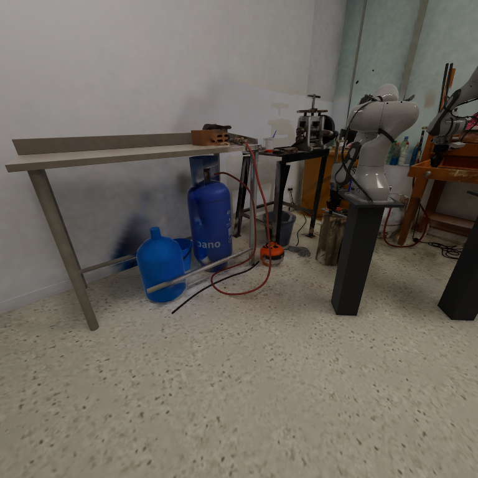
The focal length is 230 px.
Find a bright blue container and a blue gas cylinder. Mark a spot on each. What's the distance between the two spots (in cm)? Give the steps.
Bright blue container: at (156, 265), depth ~ 132.8 cm
Blue gas cylinder: at (201, 204), depth ~ 149.0 cm
Offset across the image ~ 44.3 cm
Depth offset = 149.0 - 132.8 = 16.2 cm
Distance = sqrt(offset across the image**2 + depth offset**2) = sqrt(44.3**2 + 16.2**2) = 47.2 cm
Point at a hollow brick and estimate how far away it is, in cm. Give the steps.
Location: (198, 140)
Edge pixels: (191, 138), (227, 137)
Span in the image = sqrt((227 - 191)**2 + (138 - 137)**2) = 36 px
Actual span ~ 23.4 cm
Distance from the camera = focal length * actual span / span in the image = 230 * 23.4 / 36 = 149.5 cm
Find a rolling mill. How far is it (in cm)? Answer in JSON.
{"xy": [320, 133], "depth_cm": 189.2}
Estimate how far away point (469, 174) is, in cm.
136.7
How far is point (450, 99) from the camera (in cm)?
127.9
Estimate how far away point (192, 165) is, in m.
1.458
